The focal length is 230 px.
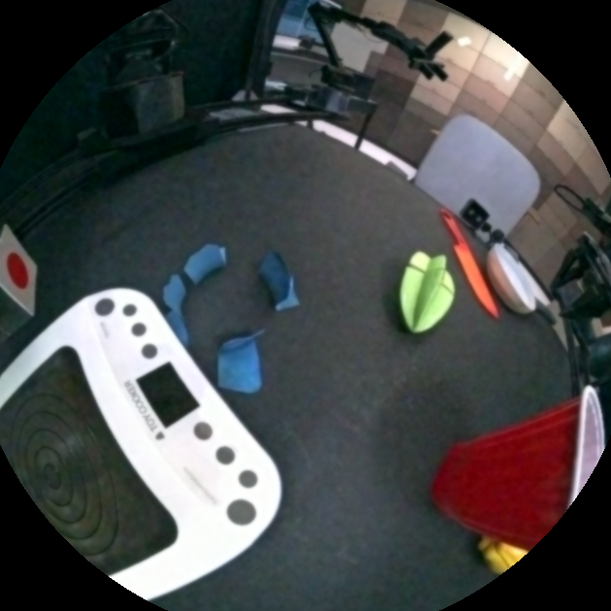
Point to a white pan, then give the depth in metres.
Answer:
(506, 278), 0.216 metres

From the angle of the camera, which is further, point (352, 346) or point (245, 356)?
point (352, 346)

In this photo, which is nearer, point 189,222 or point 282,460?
point 282,460

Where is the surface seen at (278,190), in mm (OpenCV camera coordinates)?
(-29, -126, 230)

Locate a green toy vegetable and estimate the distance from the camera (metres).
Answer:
(423, 305), 0.151 metres

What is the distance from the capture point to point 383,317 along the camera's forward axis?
0.174 m

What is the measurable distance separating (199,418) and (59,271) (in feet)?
0.643

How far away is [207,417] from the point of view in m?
0.090

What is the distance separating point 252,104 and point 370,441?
72.2cm

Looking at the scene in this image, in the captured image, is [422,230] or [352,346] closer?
[352,346]

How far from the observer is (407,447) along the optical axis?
0.125 m

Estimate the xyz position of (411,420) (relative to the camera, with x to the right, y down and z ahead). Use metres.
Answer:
(0.075, 0.081, 0.136)

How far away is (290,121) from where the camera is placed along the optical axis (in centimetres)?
39.3

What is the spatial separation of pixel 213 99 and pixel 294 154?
38.6 cm

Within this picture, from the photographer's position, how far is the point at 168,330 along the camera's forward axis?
10.8cm

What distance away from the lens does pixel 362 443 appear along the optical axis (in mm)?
122

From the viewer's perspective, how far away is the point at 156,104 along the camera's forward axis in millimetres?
165

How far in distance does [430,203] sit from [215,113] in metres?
0.491

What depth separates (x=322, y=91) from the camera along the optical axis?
424 millimetres

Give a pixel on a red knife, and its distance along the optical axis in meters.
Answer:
[466,265], 0.250 meters
